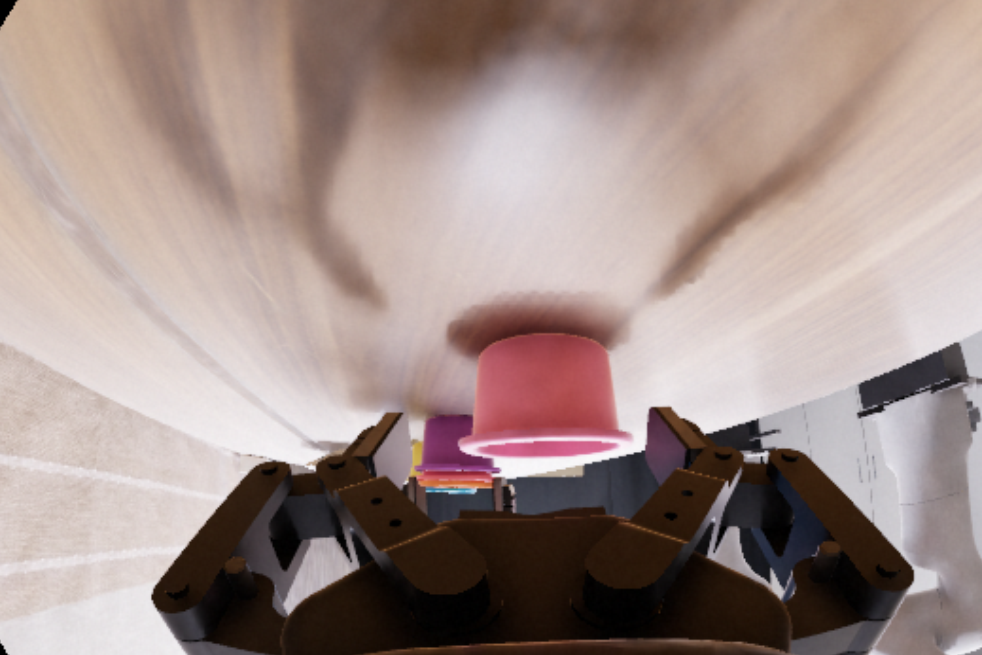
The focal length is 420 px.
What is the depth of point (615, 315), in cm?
15.3
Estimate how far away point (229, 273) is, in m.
0.114
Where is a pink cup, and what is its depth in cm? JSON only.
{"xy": [553, 390], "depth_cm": 15.2}
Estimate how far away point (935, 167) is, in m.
0.068
